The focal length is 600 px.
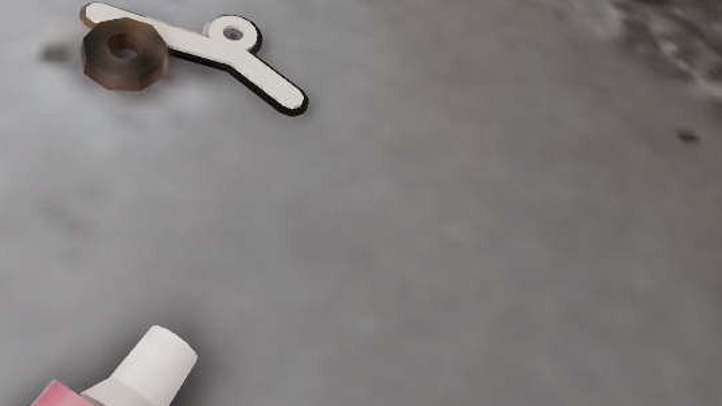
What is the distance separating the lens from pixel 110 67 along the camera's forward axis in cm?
11.9

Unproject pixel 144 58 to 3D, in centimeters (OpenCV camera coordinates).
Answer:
(-4.8, -3.2, 12.3)

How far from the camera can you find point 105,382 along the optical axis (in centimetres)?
8.6

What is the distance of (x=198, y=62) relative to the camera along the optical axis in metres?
0.13

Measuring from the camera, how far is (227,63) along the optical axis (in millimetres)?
133

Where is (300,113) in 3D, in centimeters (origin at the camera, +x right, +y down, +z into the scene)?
(-1.5, -2.0, 13.3)

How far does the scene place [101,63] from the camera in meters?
0.12

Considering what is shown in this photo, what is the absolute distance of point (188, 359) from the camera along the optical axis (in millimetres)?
92

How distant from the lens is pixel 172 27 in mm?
132

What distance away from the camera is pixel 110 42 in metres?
0.12

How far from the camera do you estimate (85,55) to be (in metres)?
0.12
